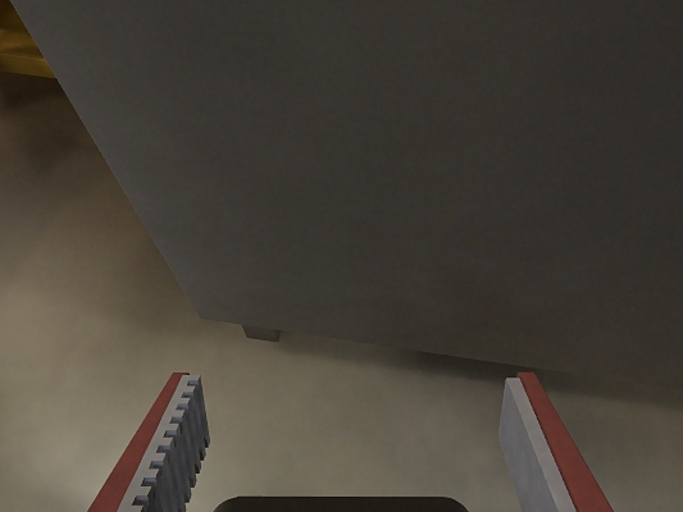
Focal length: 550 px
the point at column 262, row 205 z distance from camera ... 0.35 m
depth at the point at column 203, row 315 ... 0.55 m
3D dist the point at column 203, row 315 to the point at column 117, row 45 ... 0.34 m
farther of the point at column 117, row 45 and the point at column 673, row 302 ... the point at column 673, row 302
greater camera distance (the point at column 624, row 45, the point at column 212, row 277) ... the point at column 212, row 277
